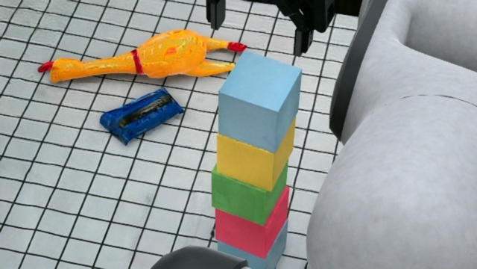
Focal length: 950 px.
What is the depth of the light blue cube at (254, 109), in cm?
106.9
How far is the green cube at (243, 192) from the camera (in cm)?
120.8
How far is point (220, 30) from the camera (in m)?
1.581
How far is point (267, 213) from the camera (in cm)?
115.3
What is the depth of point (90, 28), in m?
1.578
